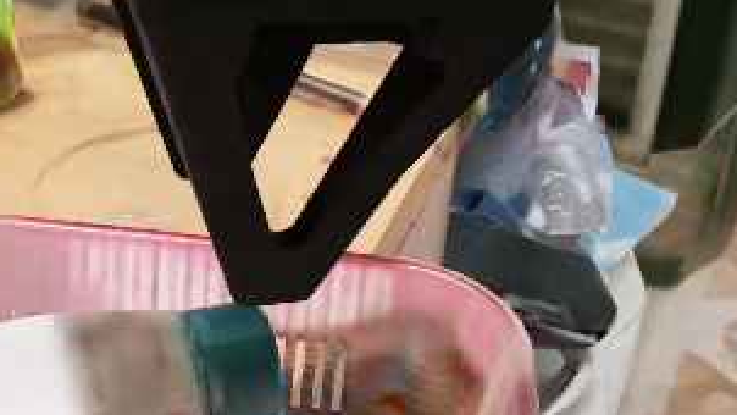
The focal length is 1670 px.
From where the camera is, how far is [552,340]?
920mm

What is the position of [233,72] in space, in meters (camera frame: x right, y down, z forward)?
(-0.020, -0.020, 0.251)

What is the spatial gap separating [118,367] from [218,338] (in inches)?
0.77

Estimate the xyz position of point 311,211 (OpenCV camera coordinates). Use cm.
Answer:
(-1.0, 0.1, 29.2)

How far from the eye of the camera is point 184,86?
250 millimetres

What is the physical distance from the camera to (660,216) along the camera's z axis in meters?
1.100

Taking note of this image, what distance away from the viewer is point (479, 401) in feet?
1.159

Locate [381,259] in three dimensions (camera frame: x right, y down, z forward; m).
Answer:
(0.003, 0.011, 0.359)

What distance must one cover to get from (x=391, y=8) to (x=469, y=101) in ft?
0.101

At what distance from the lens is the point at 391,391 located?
370mm

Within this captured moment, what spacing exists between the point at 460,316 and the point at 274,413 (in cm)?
5.3

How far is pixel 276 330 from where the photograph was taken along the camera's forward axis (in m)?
0.365

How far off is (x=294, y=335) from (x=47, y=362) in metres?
0.064

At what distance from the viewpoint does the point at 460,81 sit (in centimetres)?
26.9

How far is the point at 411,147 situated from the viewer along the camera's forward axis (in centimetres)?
28.1

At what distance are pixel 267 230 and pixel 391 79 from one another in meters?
0.034

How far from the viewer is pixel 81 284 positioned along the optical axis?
361 mm
